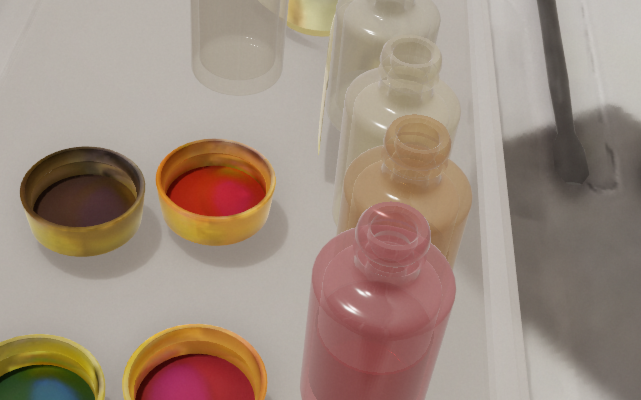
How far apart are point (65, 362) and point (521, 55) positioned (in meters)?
0.163

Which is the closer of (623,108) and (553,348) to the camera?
(553,348)

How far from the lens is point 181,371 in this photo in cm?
20.0

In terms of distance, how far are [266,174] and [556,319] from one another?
7.3 cm

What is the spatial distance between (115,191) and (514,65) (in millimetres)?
123

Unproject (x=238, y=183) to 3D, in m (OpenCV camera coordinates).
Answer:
(-0.019, -0.004, 0.239)

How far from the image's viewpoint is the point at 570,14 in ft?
1.030

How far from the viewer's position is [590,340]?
0.223 metres

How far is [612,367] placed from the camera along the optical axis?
21.8 centimetres

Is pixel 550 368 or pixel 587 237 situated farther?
pixel 587 237

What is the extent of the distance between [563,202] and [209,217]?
0.090 metres

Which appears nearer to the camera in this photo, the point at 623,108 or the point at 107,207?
the point at 107,207

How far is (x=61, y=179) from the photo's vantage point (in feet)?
0.772

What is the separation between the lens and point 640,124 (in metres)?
0.278

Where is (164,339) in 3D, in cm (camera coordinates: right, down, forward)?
(-3.0, 2.7, 19.8)

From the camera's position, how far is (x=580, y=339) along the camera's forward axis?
0.731ft

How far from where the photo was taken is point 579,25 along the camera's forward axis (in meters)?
0.310
